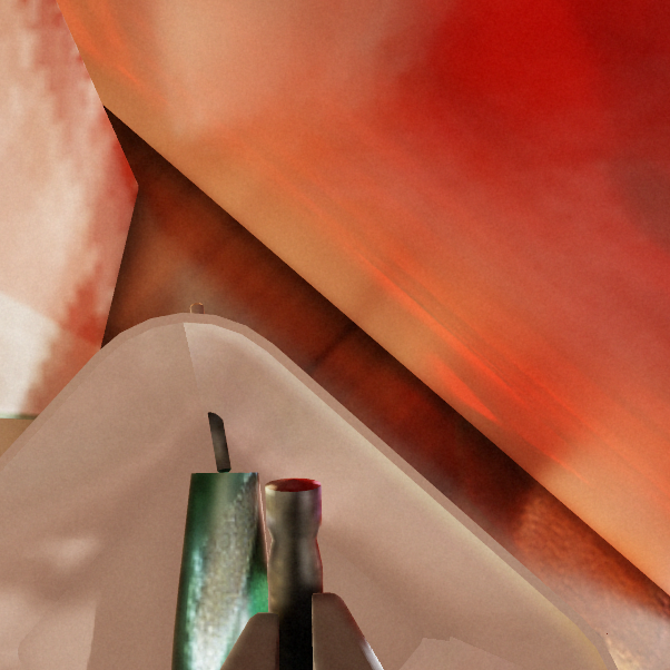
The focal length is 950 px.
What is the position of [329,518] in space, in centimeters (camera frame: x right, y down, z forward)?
(-0.1, 3.8, 19.5)

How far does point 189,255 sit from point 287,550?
111 mm

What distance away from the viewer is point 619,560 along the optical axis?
0.685ft

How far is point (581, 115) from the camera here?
6.9 cm

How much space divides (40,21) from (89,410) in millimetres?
63

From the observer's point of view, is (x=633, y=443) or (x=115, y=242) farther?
(x=115, y=242)

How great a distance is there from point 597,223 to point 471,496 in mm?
133

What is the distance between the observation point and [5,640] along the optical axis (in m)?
0.190

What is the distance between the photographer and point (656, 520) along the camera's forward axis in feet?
0.517

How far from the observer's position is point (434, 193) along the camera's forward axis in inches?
4.10

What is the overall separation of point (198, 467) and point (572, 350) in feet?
0.349

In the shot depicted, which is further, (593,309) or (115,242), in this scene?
(115,242)

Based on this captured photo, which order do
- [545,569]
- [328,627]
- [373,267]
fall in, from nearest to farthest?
[328,627], [373,267], [545,569]

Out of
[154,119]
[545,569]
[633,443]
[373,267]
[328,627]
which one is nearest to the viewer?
[328,627]

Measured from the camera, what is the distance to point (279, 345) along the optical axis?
20.7cm

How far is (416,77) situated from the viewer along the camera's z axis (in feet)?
0.273

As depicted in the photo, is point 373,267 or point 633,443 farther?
point 373,267

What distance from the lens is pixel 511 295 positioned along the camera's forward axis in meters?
0.115

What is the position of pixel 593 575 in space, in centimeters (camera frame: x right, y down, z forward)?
(5.6, 5.2, 20.8)

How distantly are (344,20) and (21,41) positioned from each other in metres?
0.043

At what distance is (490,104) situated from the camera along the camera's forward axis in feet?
0.255

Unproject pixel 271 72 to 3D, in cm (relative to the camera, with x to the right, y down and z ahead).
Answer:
(-0.7, -3.0, 11.0)
